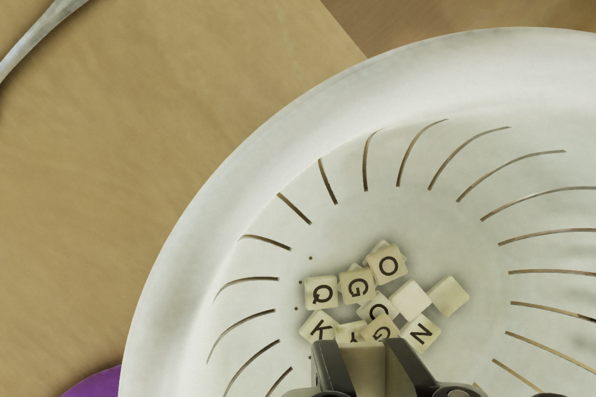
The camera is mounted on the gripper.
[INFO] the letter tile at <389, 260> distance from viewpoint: 305 mm
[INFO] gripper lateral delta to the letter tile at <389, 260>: Right 45 mm
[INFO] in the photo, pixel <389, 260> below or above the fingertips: Above
